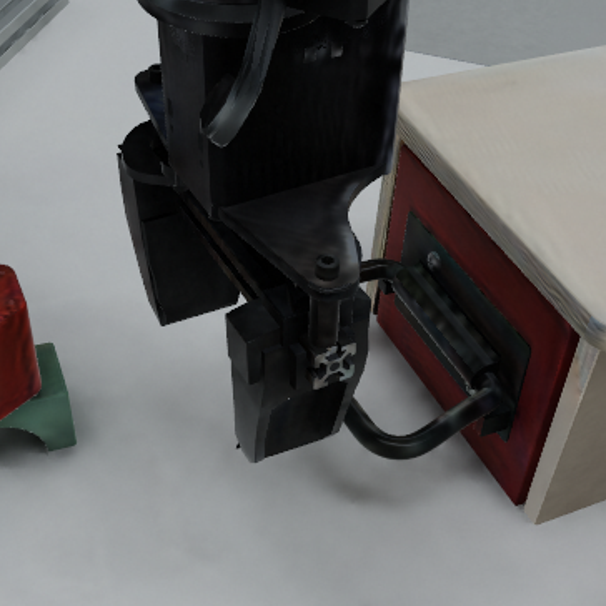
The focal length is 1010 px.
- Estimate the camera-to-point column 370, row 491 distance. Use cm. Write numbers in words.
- thirty-seven centimetres
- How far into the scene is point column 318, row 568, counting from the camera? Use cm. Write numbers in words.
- thirty-five centimetres
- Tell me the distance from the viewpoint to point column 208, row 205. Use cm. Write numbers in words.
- twenty-three centimetres
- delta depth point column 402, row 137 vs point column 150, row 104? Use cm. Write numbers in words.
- twelve centimetres
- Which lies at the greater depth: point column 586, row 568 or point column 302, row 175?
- point column 586, row 568
